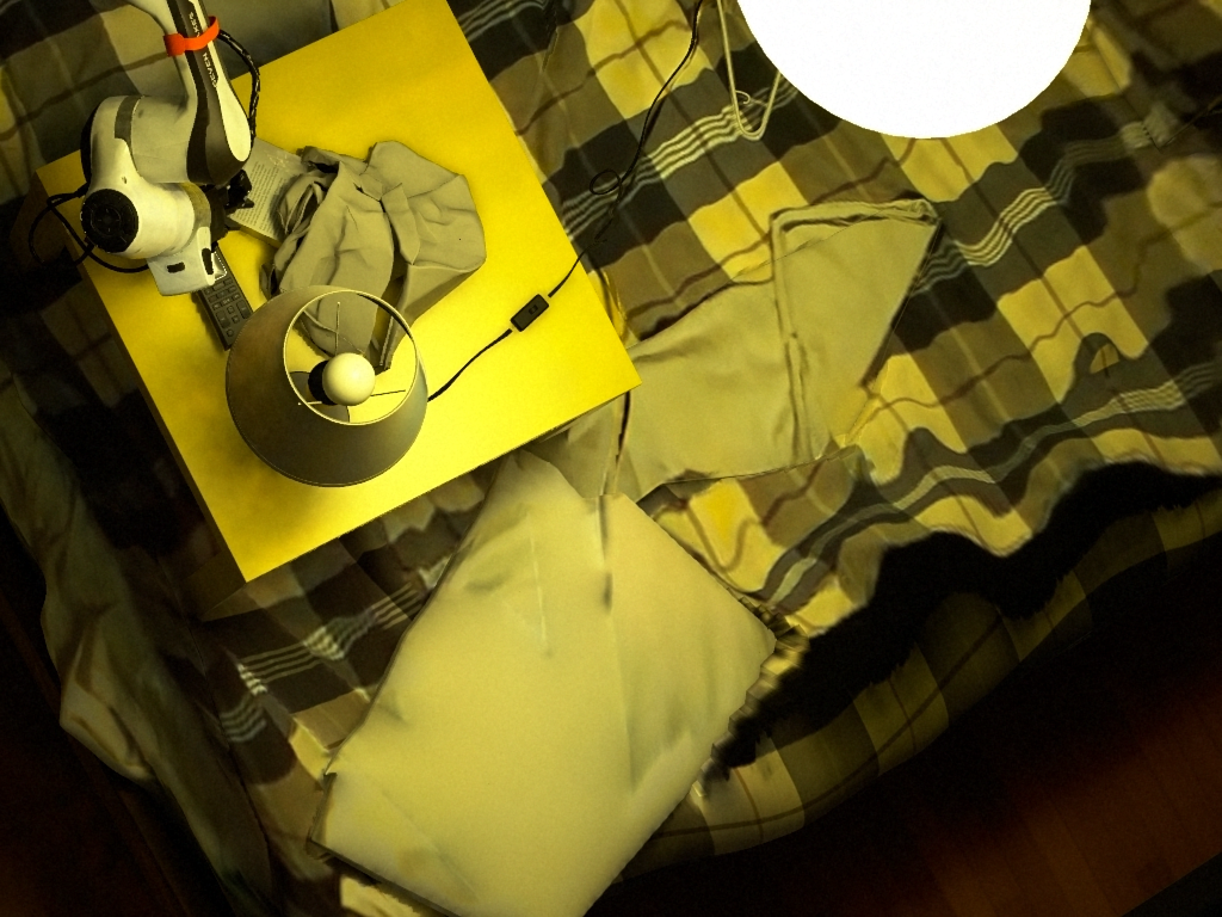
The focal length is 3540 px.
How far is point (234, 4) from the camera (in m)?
4.673
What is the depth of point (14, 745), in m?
5.151
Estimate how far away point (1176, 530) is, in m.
4.905
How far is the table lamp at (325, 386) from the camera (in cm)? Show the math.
Actual span ≈ 22.9 cm
Edges: (225, 386), (428, 386)
Span in pixels = 428 - 225 = 203 px
Depth = focal length * actual span / span in pixels = 3540 * 22.9 / 203 = 399.3 cm
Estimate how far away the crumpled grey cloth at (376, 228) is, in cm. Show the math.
Actual span ≈ 25.8 cm
Edges: (274, 209), (485, 250)
Span in pixels = sqrt((485 - 274)^2 + (250 - 209)^2) = 215 px
Depth = focal length * actual span / span in pixels = 3540 * 25.8 / 215 = 424.8 cm
